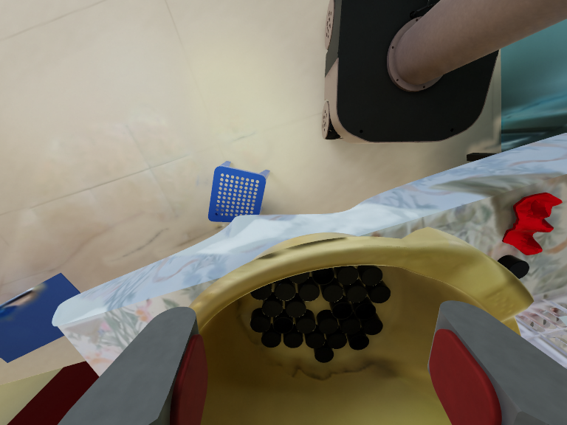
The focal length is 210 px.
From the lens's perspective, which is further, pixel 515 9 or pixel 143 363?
pixel 515 9

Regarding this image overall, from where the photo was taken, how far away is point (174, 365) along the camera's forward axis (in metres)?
0.07

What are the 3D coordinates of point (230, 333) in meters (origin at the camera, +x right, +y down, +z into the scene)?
(-0.086, 0.197, 0.336)

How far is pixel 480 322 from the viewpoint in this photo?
0.08 m

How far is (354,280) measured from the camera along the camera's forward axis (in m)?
0.33

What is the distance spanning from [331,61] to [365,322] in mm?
778

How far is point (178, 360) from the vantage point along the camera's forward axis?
0.231ft

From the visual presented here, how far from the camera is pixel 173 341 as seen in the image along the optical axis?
0.08 metres

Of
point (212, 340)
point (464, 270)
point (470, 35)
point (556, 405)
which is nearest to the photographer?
point (556, 405)

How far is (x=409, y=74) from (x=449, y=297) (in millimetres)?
638

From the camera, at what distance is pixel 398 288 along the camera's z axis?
13.83 inches

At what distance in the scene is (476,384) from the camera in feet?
0.21

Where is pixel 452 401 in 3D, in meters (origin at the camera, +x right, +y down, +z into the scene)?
(0.063, 0.070, 0.077)

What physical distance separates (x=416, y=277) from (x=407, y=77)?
2.026 feet

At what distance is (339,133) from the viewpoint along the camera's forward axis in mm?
773

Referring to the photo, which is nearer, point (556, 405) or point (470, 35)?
point (556, 405)
